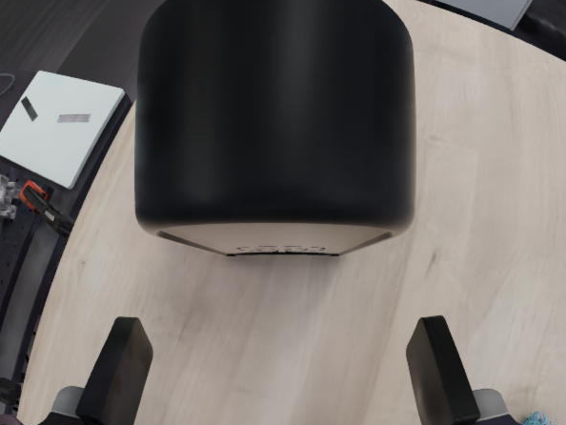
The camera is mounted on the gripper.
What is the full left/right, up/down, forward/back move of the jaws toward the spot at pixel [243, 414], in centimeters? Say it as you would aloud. three centimetres to the left / twelve centimetres down / two centimetres forward
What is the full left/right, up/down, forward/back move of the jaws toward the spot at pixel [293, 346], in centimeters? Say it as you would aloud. one centimetre to the right / nine centimetres down / five centimetres forward
